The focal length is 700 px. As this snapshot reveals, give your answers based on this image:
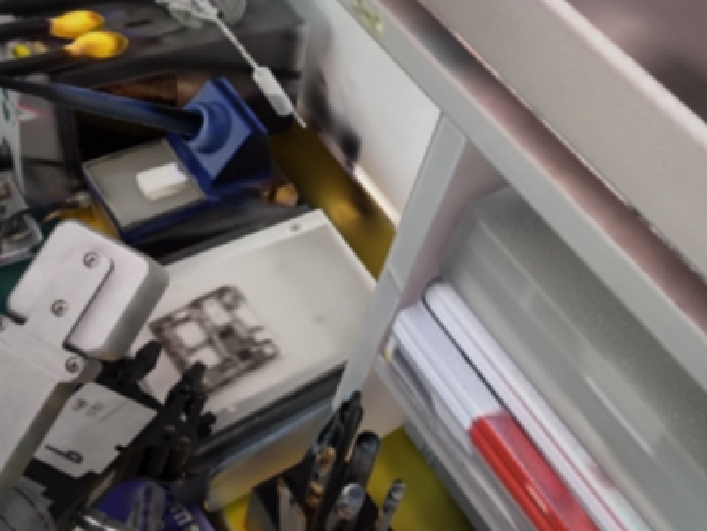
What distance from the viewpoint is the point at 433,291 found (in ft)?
1.050

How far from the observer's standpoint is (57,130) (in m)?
0.536

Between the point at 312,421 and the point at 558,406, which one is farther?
the point at 312,421

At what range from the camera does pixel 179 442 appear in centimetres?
36.8

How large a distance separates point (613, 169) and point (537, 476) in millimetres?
151

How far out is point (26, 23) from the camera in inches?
20.05

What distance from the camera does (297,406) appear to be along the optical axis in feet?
1.586

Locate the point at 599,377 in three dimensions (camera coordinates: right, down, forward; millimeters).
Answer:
(92, 42, 258)

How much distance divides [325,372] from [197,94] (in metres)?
0.243

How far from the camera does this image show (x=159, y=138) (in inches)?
22.79

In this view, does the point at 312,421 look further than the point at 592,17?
Yes

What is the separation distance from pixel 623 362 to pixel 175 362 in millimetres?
311

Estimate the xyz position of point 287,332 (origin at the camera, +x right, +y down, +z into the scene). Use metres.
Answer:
(-0.046, 0.047, 0.507)

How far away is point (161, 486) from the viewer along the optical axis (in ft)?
1.576

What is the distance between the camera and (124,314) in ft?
0.867

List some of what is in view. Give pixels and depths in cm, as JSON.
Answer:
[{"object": "soldering iron stand tray", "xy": [135, 208], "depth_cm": 53.8}, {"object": "red white packs", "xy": [604, 513], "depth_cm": 27.7}]

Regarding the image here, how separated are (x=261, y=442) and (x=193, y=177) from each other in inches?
8.98

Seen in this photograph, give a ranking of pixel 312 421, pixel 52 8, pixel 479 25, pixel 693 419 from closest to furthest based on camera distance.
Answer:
pixel 479 25 < pixel 693 419 < pixel 312 421 < pixel 52 8
